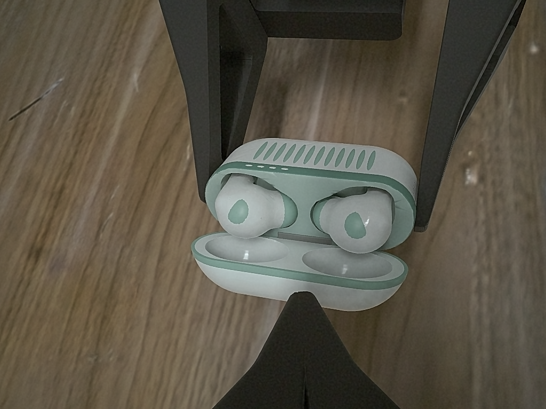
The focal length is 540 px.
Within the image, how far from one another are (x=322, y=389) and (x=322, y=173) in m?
0.08

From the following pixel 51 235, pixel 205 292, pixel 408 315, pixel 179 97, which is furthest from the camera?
pixel 179 97

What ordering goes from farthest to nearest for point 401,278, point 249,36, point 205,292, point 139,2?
point 139,2, point 205,292, point 249,36, point 401,278

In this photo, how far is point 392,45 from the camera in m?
0.28

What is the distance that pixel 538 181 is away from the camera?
233 mm

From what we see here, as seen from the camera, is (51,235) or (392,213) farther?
(51,235)

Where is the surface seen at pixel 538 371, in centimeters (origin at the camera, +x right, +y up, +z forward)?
(9.9, -6.3, 20.1)

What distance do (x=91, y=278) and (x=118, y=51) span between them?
139 mm

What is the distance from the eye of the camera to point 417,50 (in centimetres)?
27.4

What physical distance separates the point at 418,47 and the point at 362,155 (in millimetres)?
145

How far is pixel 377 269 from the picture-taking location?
0.490 feet

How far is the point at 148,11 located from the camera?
12.77 inches

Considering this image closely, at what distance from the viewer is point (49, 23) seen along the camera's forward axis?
1.105ft

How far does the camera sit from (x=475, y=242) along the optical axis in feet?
0.74

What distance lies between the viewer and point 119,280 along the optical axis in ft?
0.82

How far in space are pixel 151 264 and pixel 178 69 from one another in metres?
0.12

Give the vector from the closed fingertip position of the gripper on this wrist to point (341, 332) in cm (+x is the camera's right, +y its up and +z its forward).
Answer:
(2.2, -2.9, 10.4)

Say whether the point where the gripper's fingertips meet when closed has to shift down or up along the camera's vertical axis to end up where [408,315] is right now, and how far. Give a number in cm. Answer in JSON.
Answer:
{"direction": "down", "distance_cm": 2.1}

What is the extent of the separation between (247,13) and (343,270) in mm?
95

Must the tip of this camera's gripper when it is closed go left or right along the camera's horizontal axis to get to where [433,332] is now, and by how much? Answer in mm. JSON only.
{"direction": "right", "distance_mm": 58}

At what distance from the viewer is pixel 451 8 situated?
0.13 meters

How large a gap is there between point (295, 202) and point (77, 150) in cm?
17.9

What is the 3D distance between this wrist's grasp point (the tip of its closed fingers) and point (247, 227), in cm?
3.7

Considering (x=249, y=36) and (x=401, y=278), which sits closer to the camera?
(x=401, y=278)

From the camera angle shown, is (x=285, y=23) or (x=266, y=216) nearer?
(x=266, y=216)

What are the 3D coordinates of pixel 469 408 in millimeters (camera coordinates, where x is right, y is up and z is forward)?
(73, -76, 200)

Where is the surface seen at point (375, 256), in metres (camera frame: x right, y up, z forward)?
(0.028, -0.015, 0.149)
